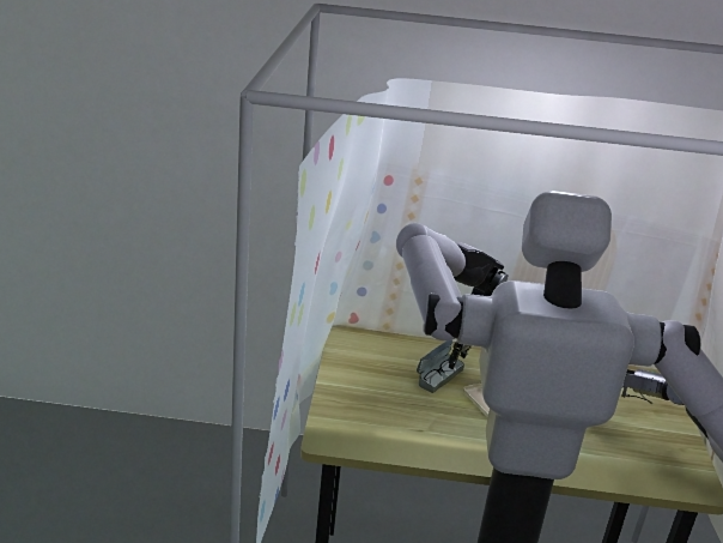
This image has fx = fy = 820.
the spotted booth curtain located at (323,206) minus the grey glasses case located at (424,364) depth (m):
-0.5
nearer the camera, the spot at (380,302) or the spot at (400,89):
spot at (400,89)
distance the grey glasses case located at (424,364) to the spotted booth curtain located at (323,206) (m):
0.7
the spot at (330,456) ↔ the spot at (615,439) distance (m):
0.7
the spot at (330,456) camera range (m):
1.9
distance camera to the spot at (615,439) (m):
2.1
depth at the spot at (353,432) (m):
2.0
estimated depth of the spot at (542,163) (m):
2.1
